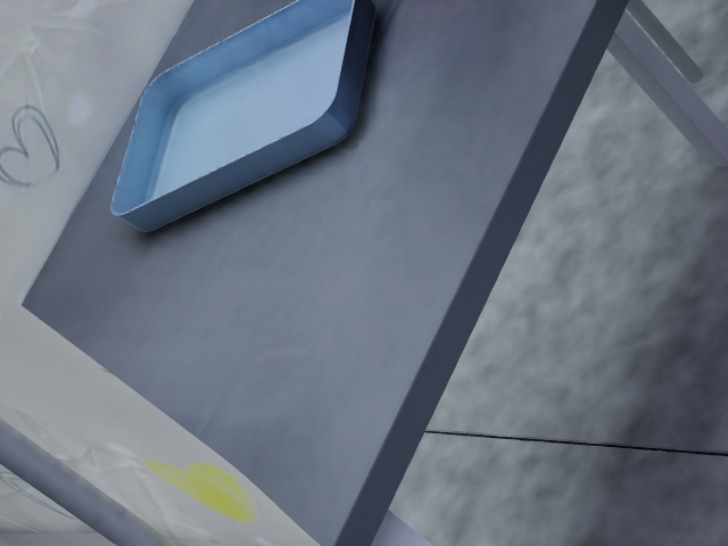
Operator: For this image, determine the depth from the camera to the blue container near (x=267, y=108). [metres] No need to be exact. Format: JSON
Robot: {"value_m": 1.7}
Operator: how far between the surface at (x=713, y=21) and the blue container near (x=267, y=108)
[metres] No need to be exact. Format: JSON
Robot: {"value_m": 1.1}
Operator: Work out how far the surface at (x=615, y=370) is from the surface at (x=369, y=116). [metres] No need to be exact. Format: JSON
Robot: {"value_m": 0.8}
